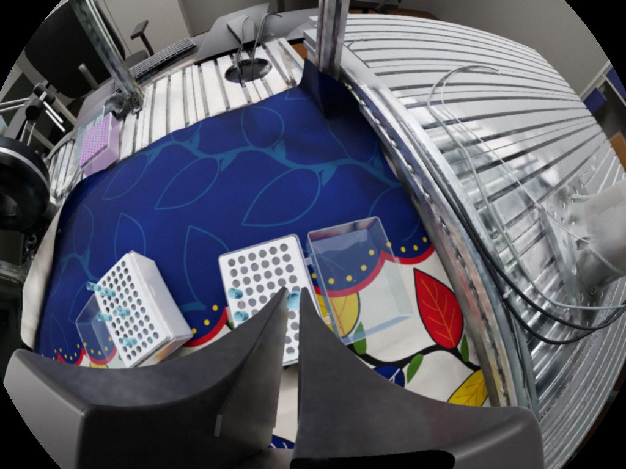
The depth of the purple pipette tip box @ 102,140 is 11.0 in.
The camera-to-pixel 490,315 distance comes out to 7.7 in.
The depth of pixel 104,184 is 12.4 in.
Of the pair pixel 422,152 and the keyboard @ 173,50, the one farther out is the keyboard @ 173,50.
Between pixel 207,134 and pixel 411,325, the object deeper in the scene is pixel 207,134.
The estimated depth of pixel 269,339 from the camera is 2.9 in.
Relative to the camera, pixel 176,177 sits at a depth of 12.4 in.
